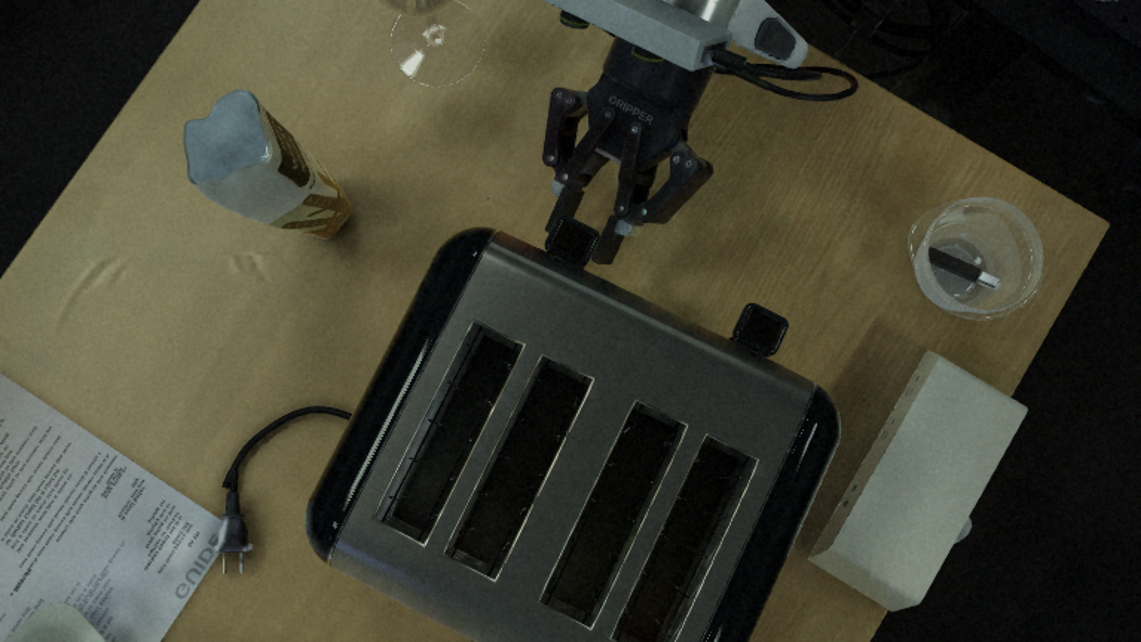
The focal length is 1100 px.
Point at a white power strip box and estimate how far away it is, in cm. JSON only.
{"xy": [950, 465], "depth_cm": 80.6}
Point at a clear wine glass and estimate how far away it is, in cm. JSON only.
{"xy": [430, 45], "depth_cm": 89.7}
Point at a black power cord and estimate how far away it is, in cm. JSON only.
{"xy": [235, 532], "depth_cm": 83.1}
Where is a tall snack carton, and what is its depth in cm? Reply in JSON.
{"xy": [241, 180], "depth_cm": 70.8}
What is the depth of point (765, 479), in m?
0.68
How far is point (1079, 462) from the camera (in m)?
1.60
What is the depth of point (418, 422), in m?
0.68
